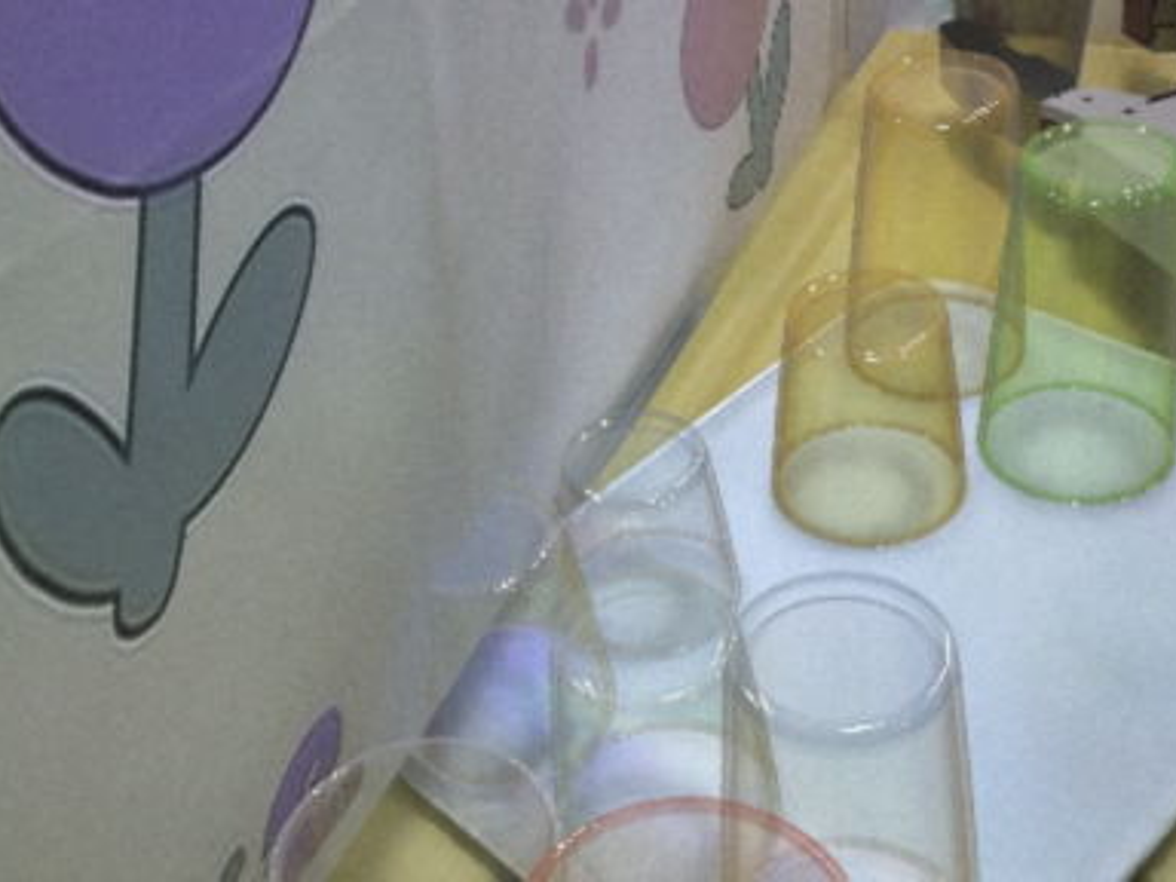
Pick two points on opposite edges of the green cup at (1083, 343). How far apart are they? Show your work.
Actual size ≈ 15.3 cm
Endpoints: (1073, 504), (1097, 119)
Apparent size = √((1097 - 1073)² + (504 - 119)²) = 386 px
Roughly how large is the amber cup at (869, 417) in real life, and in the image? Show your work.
Actual size ≈ 11.4 cm
Endpoints: (869, 267), (869, 548)
Apparent size = 548 - 267 = 281 px
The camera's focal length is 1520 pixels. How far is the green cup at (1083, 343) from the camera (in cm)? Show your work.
Depth = focal length · actual size / apparent size = 1520 · 15.3 / 386 = 60.2 cm
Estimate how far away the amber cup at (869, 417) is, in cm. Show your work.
Depth = focal length · actual size / apparent size = 1520 · 11.4 / 281 = 61.7 cm
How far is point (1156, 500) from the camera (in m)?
0.618
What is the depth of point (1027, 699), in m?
0.547
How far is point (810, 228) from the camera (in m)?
0.825
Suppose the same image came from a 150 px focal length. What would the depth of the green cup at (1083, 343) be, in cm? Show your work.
Depth = focal length · actual size / apparent size = 150 · 15.3 / 386 = 5.9 cm
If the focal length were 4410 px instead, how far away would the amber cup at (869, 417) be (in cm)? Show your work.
Depth = focal length · actual size / apparent size = 4410 · 11.4 / 281 = 178.9 cm
